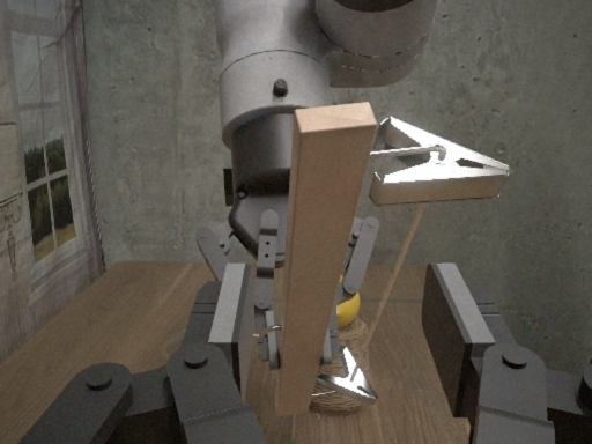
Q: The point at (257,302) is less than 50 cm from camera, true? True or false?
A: true
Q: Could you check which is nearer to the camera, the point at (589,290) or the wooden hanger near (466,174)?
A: The wooden hanger near (466,174) is the nearer one.
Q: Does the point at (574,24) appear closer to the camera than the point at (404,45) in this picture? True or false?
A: false
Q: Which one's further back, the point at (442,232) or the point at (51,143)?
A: The point at (442,232) sits farther back.
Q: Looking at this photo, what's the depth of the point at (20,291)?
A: Its depth is about 88.1 cm.
